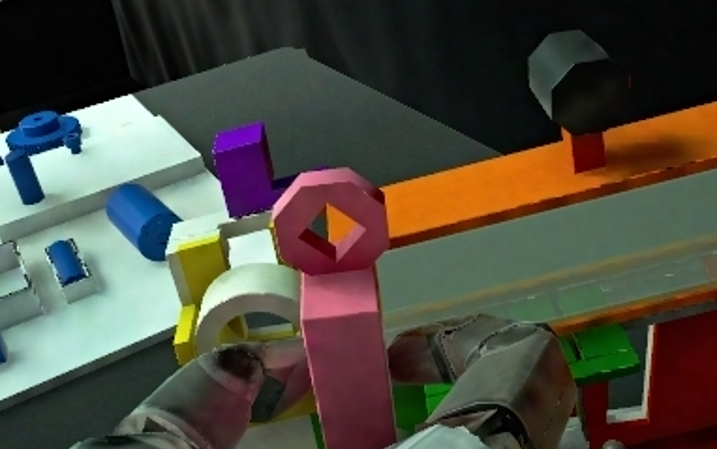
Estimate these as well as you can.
At what distance from the camera does the point at x=194, y=205 appear?
55cm.
Is the distance from the camera to the point at x=297, y=164 greater than the distance to the thick blue cylinder at x=137, y=201? Return a boolean.
True
Along the camera's optical axis, how much farther is the point at x=134, y=198 than the point at x=410, y=397?
22cm.
Please tell me whether the point at x=312, y=207 or the point at x=119, y=348 is farther from the camera.
The point at x=119, y=348.
Distance of the point at x=36, y=327 from the lens?
45cm.
If you stretched a string from the point at x=312, y=207 straight to the thick blue cylinder at x=137, y=201, how long would it be?
34cm.
How much distance lies between the point at x=36, y=327 and the point at x=297, y=164, point to point?
23cm.
